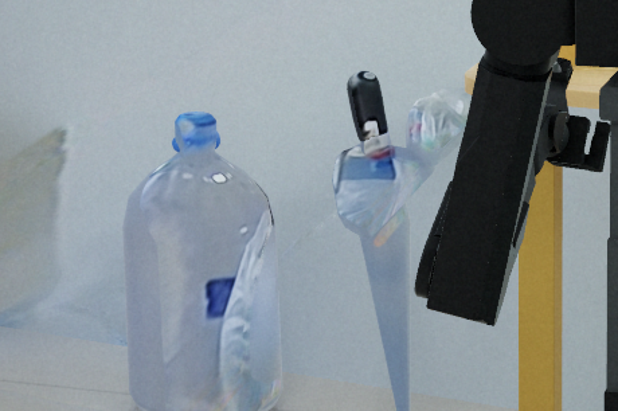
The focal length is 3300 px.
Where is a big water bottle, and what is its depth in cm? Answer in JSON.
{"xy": [230, 263], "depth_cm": 556.2}
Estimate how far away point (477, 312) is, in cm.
404.7
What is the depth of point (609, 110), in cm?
378.7
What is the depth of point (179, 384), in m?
5.613
